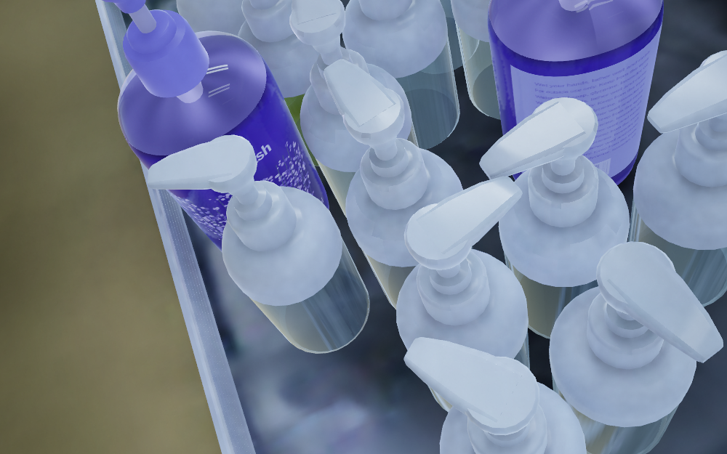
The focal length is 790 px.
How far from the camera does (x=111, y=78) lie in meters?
0.482

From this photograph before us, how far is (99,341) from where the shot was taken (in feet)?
1.295

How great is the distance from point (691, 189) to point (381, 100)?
129mm

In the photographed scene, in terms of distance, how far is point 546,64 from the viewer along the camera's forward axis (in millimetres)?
331

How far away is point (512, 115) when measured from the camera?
14.90 inches

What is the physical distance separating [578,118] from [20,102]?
0.357 meters

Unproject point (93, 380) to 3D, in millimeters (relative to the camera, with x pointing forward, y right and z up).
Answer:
(385, -131, -75)

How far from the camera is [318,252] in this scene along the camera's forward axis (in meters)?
0.348

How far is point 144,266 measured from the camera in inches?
16.18

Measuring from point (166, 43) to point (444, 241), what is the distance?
0.146m

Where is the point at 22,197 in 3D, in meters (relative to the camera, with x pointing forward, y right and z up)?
(0.451, -0.194, 0.017)

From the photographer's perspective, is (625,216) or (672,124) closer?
(672,124)

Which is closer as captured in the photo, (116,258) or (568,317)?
(568,317)

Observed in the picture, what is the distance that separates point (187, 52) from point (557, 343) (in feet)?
0.623

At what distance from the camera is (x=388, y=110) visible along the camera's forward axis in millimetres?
298

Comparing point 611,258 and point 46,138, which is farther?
point 46,138

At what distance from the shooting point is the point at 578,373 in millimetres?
295

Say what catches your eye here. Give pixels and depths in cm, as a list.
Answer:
- pump bottle (302, 284): 34.9 cm
